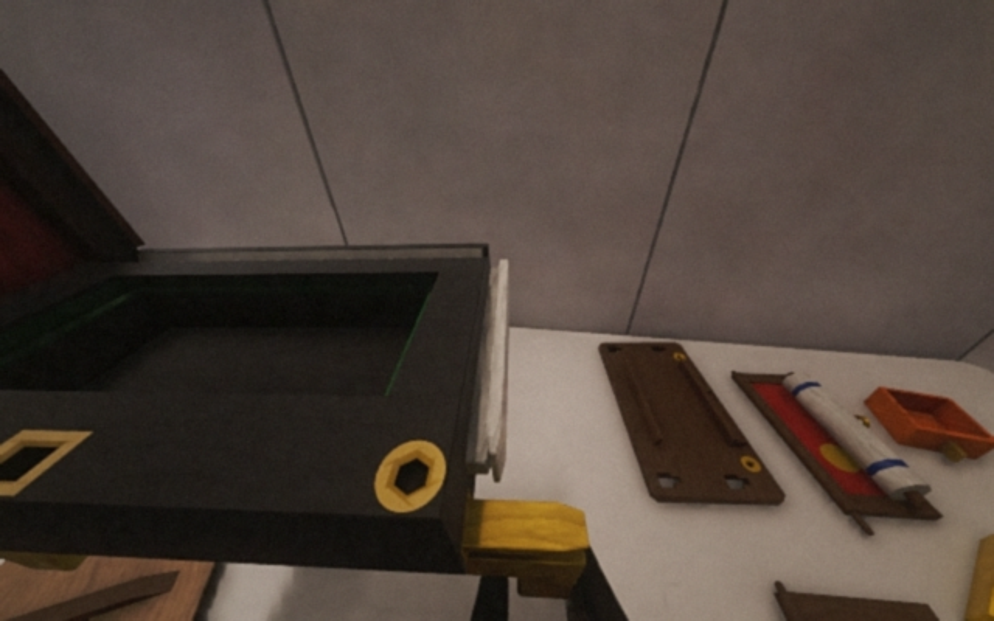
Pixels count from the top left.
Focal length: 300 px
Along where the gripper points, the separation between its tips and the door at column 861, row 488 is 0.128 m.
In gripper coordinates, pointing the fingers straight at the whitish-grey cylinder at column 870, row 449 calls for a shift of 0.301 m to the right and 0.081 m down.
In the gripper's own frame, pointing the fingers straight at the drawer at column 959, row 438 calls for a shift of 0.393 m to the right and 0.080 m down.
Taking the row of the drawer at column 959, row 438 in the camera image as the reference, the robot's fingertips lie below it.
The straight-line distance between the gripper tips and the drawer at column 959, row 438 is 0.429 m.
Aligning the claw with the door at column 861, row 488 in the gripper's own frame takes 0.289 m to the right and 0.110 m down.
